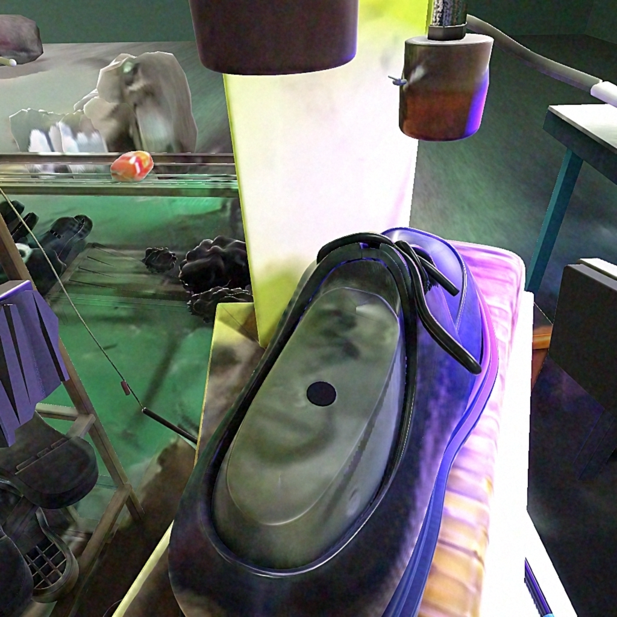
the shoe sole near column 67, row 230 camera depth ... 1802mm
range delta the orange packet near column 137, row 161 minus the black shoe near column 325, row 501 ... 1382mm
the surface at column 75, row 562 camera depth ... 708mm
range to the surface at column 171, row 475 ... 994mm
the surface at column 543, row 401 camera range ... 1329mm
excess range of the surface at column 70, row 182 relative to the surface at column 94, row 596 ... 709mm
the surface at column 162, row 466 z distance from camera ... 1012mm
